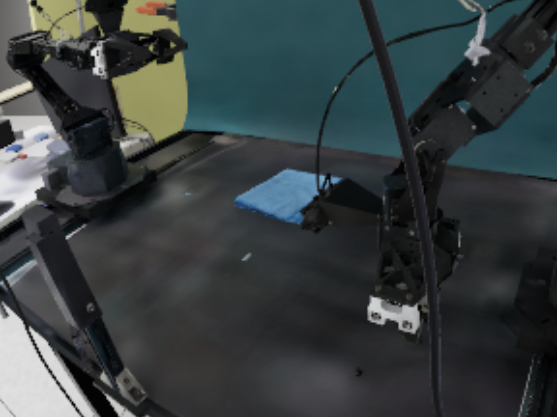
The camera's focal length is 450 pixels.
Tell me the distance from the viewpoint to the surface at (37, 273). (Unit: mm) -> Roughly 729 mm.
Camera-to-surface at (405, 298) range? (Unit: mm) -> Depth: 358 mm.
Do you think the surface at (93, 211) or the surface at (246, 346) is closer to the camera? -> The surface at (246, 346) is closer.
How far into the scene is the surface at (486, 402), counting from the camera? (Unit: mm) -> The depth is 378 mm.
